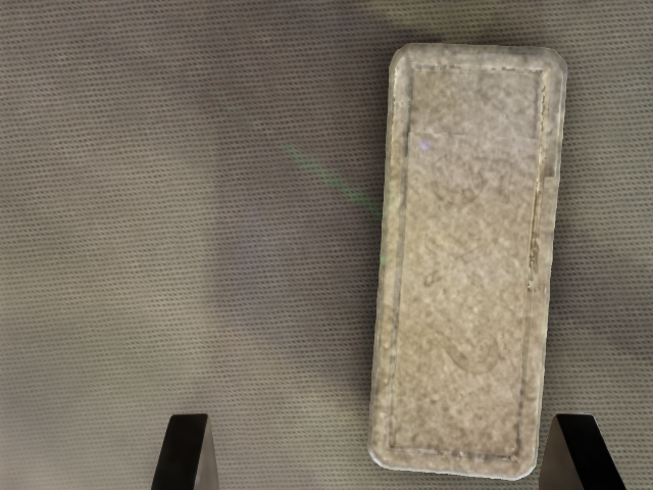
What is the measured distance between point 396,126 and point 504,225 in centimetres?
4.3

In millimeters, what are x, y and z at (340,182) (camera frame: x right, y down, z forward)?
(5, -21, 234)

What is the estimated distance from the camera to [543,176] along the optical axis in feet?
0.651

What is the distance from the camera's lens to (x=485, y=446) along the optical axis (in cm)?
20.7

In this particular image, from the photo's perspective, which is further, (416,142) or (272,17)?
(272,17)

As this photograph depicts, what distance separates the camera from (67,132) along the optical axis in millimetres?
236

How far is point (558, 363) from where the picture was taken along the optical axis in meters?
0.230

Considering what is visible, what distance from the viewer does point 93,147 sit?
9.31 inches

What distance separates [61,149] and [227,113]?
0.059 m

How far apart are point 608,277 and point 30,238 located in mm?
198

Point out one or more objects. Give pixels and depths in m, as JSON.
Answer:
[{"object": "whiteboard eraser", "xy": [446, 184], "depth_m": 0.202}]

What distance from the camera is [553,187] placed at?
19.9 centimetres

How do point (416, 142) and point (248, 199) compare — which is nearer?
point (416, 142)

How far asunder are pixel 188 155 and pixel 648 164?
0.504ft

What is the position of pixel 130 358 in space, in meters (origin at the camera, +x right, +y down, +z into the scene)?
(-0.070, 0.041, 0.246)

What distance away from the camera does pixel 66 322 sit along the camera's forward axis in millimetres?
245

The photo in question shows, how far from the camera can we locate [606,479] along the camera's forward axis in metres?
0.113

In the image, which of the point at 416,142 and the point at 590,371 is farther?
the point at 590,371
